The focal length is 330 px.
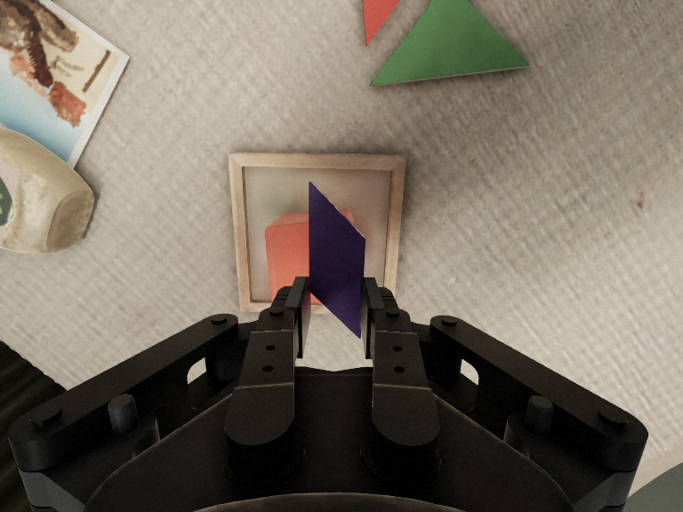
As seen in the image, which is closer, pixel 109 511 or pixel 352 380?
pixel 109 511

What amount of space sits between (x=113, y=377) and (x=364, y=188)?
0.189 meters

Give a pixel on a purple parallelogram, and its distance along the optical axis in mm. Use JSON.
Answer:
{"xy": [329, 249], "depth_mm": 150}

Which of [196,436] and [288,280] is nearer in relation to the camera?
[196,436]

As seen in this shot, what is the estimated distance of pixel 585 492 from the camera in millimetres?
63

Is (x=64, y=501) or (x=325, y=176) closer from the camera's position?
(x=64, y=501)

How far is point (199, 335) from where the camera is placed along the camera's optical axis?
101 millimetres

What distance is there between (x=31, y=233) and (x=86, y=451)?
8.17 inches

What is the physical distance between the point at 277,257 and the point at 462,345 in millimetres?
128

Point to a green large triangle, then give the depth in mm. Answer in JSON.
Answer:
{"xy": [466, 41], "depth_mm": 207}

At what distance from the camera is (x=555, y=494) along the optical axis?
56mm

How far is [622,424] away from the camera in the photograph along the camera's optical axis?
6.8 centimetres

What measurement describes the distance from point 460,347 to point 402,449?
0.169ft

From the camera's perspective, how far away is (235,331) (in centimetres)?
10.9

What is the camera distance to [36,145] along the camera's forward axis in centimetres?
21.5

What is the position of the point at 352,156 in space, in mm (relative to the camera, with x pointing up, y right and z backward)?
(67, 8, -226)

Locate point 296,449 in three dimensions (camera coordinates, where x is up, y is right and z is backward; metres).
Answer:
(-0.036, -0.008, -0.062)

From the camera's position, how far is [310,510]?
0.027m

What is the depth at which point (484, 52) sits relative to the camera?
0.208m
